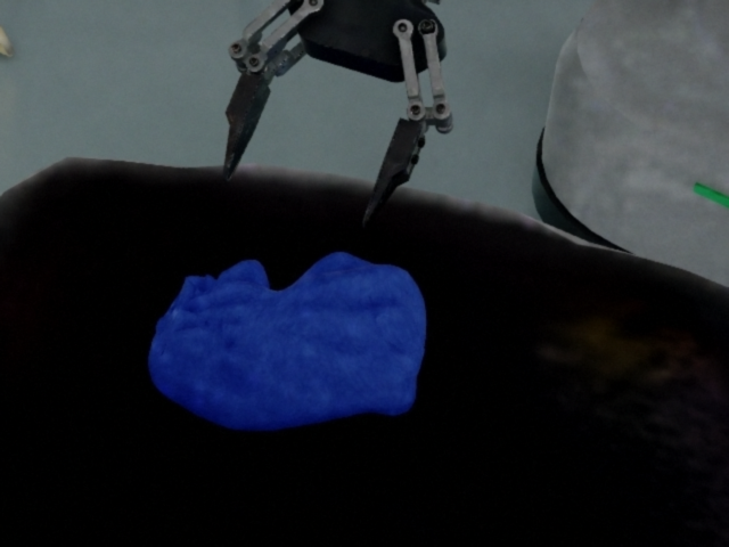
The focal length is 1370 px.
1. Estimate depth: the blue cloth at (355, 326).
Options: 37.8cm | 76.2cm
76.2cm
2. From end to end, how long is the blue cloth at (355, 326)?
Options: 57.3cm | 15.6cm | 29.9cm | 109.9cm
15.6cm
